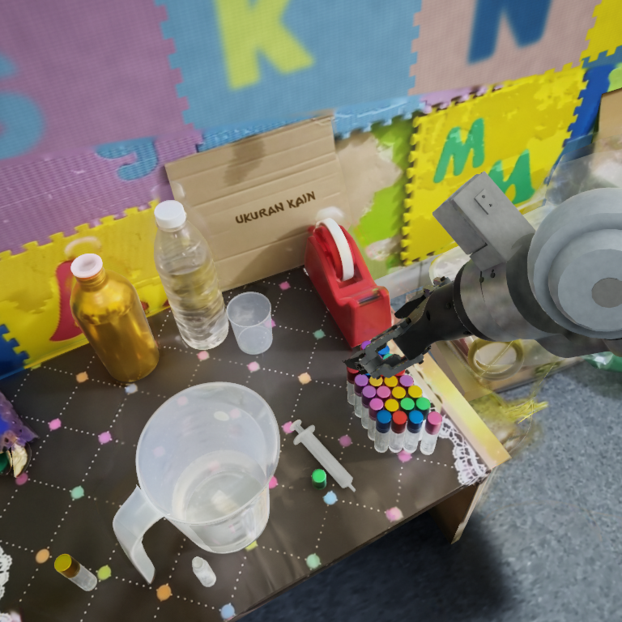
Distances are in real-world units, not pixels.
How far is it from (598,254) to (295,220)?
546 mm

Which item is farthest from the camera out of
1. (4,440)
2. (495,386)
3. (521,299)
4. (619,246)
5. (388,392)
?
(495,386)

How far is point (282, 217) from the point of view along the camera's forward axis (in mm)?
842

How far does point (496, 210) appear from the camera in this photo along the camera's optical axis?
1.438 ft

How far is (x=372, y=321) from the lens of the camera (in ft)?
2.580

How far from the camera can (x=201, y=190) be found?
770 mm

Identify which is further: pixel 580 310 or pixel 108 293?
pixel 108 293

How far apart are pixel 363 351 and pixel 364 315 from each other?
184 mm

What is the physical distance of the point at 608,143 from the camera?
100.6 centimetres

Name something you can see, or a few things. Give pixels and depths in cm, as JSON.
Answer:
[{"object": "gold bottle", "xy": [105, 327], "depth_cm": 69.1}, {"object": "red tape dispenser", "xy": [367, 315], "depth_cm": 77.5}, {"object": "clear plastic measuring jug", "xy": [223, 436], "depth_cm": 65.9}, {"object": "small clear cup", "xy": [255, 331], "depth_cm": 76.6}, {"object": "clear water bottle", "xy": [181, 252], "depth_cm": 67.6}]

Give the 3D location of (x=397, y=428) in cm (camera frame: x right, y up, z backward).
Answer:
(9.4, -12.8, -66.5)

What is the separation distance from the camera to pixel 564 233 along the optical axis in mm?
370

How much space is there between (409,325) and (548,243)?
0.186 metres

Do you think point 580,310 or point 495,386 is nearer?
point 580,310

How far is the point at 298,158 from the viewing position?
0.800 meters

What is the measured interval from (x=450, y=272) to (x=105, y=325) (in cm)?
58.3

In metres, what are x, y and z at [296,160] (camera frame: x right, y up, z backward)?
(-0.020, 0.197, -0.801)

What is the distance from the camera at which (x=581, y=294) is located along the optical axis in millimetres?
362
